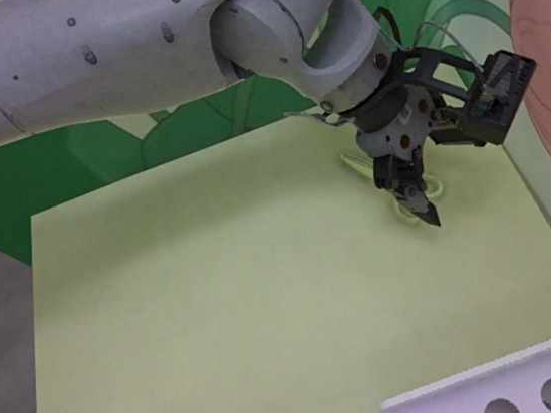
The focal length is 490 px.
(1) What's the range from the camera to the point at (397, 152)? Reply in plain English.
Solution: 42 centimetres.
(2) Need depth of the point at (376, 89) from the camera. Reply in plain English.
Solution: Roughly 39 centimetres from the viewpoint.
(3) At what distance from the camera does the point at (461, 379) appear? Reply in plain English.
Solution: Looks like 32 centimetres.
